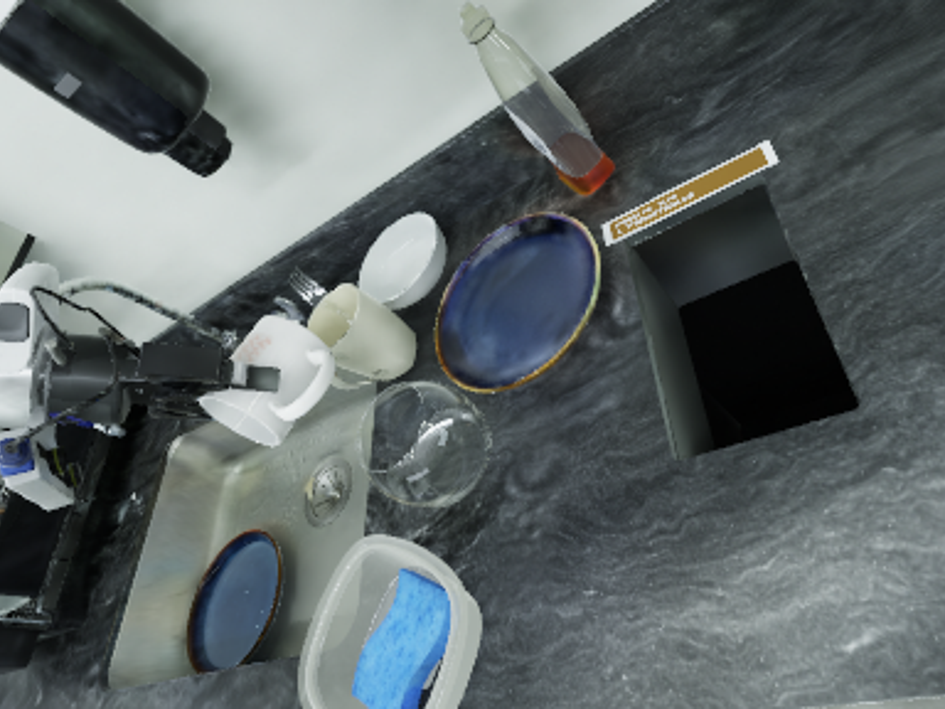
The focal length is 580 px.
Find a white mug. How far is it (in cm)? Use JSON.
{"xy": [267, 414], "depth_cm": 51.1}
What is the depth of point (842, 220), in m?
0.49
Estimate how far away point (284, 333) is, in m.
0.54
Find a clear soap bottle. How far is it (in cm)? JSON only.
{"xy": [518, 67], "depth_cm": 55.2}
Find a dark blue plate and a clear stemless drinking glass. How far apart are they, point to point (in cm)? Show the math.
Dark blue plate: pixel (488, 318), depth ≈ 67.3 cm
Clear stemless drinking glass: pixel (429, 427), depth ≈ 52.7 cm
Offset across the image ≈ 11.6 cm
Depth offset = 67.3 − 52.7 = 14.6 cm
Total distance = √(offset across the image² + depth offset²) = √(11.6² + 14.6²) = 18.6 cm
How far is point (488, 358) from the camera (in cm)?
64.7
